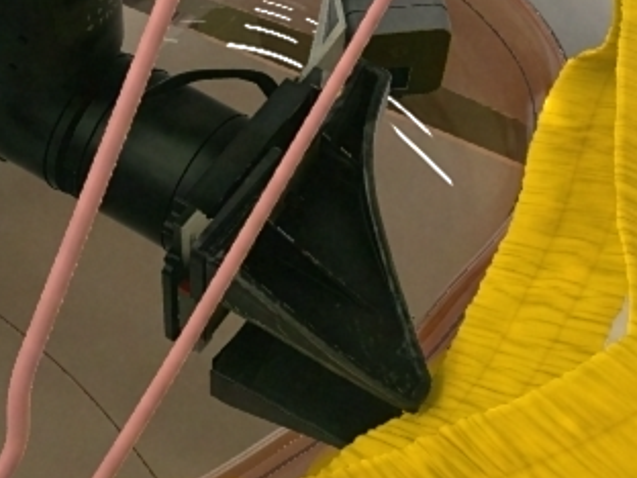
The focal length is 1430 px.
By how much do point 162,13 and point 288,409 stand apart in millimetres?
256

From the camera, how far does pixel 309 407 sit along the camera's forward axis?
511mm

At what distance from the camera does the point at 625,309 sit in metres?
0.46

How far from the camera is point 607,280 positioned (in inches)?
18.49

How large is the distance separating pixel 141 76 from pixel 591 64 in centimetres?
25.9

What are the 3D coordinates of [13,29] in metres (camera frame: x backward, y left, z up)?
(-0.472, 0.098, 0.068)

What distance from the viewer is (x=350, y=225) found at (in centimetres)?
49.0

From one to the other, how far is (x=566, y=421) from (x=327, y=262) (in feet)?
0.47

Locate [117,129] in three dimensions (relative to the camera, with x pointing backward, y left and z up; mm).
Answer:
(-276, 38, 21)

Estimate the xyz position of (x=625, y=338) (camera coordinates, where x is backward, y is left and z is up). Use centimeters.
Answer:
(-35.8, -7.8, -2.5)

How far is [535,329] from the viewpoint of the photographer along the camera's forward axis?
466mm

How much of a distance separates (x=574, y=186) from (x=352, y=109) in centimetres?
8.3

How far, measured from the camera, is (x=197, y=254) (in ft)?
1.51

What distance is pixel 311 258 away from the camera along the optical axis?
1.543 feet

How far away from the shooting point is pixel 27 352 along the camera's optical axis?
27.5 centimetres

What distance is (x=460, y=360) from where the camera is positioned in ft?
1.55

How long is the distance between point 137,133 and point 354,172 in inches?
3.07
